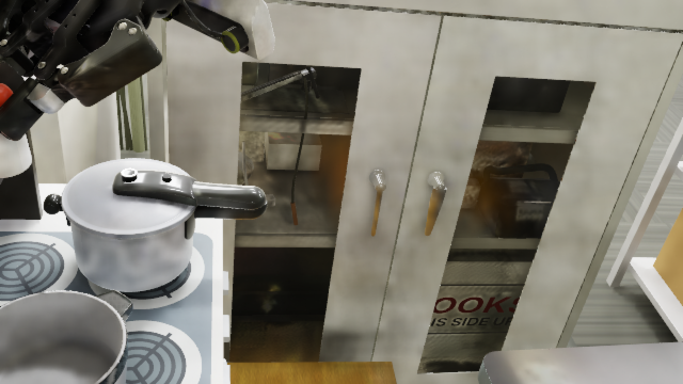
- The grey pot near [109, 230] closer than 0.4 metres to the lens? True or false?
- false
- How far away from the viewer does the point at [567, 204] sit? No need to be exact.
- approx. 1.31 metres
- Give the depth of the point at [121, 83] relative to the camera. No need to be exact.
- approx. 0.42 metres
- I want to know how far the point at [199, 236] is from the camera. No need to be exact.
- approx. 0.76 metres
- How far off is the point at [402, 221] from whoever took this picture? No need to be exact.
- approx. 1.27 metres
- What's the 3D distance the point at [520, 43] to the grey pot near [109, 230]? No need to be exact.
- approx. 0.76 metres
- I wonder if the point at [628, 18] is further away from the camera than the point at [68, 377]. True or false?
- true
